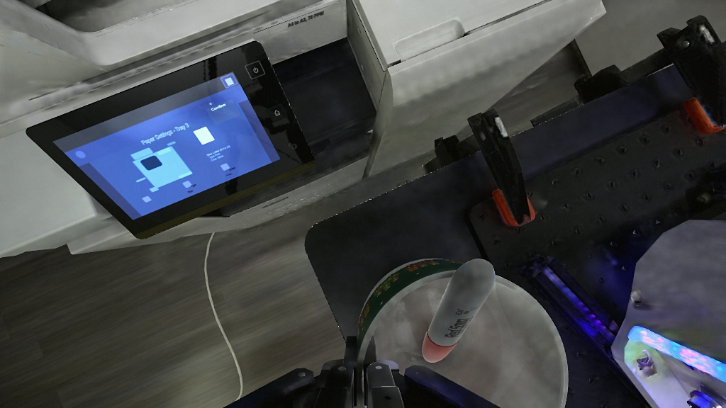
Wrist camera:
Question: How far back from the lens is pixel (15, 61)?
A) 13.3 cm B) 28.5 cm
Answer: B

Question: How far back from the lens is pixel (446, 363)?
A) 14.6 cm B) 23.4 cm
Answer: B

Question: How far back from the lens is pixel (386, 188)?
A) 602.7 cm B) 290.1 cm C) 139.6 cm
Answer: C

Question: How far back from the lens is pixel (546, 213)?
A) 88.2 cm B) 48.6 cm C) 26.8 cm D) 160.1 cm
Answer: C

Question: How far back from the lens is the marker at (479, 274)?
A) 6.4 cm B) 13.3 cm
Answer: B

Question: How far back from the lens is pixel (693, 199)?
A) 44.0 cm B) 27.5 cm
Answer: B

